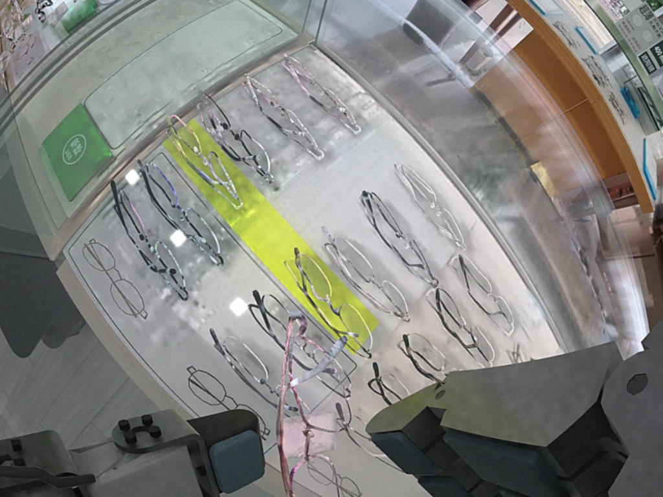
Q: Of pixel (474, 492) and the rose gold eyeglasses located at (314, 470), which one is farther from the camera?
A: The rose gold eyeglasses located at (314, 470) lies farther out.
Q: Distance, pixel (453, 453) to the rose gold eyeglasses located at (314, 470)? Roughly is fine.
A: I'd say 0.08 meters.
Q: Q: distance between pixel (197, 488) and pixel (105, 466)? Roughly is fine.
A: I'd say 0.03 meters.
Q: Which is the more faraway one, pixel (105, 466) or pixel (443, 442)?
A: It would be pixel (443, 442).
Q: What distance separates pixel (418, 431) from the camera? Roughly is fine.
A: Estimated at 0.07 meters.
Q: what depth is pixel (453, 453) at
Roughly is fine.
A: Around 0.07 meters.
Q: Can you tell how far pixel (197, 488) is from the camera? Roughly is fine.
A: Estimated at 0.06 meters.
